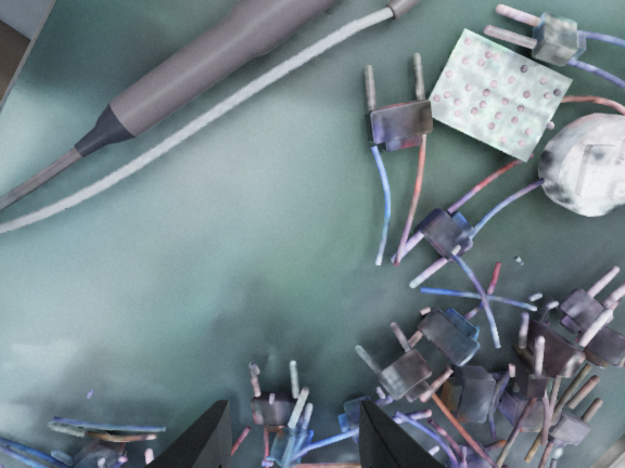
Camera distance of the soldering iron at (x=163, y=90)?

147 mm

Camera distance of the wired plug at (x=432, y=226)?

188 mm

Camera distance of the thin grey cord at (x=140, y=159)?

156 mm

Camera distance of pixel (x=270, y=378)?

207 mm

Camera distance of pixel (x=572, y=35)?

167 mm

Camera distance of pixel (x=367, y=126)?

176 mm

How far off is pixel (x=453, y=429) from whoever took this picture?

232 mm

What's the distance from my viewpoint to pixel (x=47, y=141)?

162 mm

